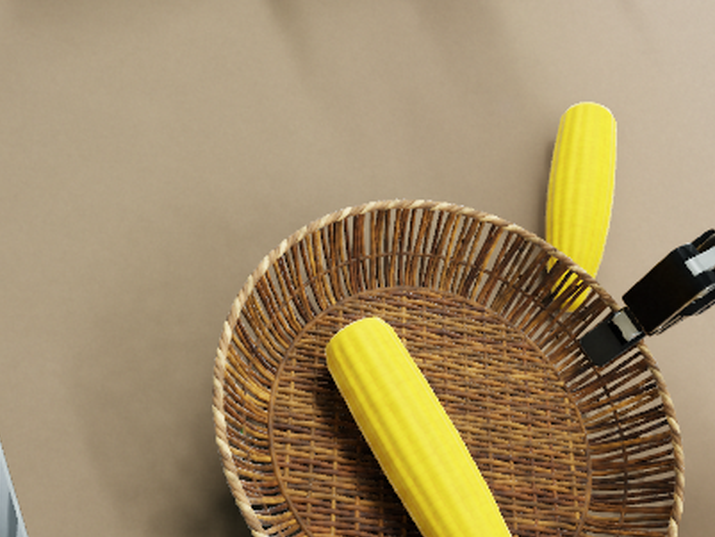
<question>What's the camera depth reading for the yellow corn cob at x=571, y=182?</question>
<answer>The camera is separated from the yellow corn cob at x=571, y=182 by 0.739 m.</answer>
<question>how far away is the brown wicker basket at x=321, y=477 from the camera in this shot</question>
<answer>In this image, the depth of the brown wicker basket at x=321, y=477 is roughly 0.552 m.</answer>
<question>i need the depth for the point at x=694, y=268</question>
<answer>The range from the camera to the point at x=694, y=268 is 0.542 m.</answer>
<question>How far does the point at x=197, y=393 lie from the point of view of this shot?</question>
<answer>From the look of it, the point at x=197, y=393 is 0.618 m from the camera.</answer>
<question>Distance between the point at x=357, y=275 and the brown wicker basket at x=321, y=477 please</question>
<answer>The Euclidean distance from the point at x=357, y=275 to the brown wicker basket at x=321, y=477 measures 0.131 m.</answer>
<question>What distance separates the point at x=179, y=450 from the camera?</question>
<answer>The camera is separated from the point at x=179, y=450 by 0.597 m.</answer>
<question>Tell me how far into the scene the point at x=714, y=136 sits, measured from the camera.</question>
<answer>The distance between the camera and the point at x=714, y=136 comes out to 0.878 m.</answer>
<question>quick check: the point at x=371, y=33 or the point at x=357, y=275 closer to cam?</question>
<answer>Between the point at x=371, y=33 and the point at x=357, y=275, the one closer to the camera is the point at x=357, y=275.</answer>
